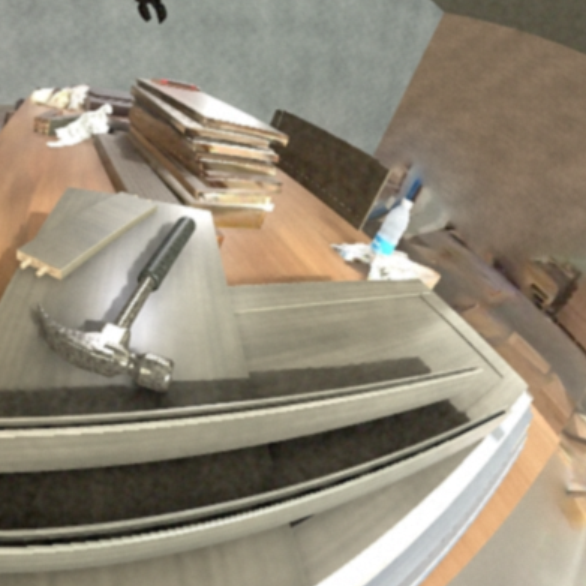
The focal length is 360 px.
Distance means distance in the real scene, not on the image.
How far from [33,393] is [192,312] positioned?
165mm

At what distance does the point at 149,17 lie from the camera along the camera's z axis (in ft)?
3.358

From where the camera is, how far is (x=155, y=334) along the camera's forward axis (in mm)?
287

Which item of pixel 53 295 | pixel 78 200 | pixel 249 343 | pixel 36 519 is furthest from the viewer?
pixel 78 200

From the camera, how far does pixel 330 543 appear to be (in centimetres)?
19.8

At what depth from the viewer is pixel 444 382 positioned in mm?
332

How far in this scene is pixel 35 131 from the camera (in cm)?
99.7

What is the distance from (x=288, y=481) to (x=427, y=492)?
0.129 m

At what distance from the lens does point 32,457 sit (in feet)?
0.477

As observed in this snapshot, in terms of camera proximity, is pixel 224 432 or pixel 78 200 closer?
pixel 224 432

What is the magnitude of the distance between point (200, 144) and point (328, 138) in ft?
2.583

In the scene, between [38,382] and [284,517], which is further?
[38,382]

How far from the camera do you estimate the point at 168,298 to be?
1.088ft

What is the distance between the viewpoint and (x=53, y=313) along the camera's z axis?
0.836 ft

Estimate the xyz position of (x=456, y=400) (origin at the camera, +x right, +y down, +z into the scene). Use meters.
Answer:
(0.201, 0.128, 0.398)

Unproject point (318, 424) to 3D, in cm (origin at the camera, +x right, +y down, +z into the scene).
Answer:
(2.0, 9.8, 25.9)

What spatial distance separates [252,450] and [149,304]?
0.538 feet
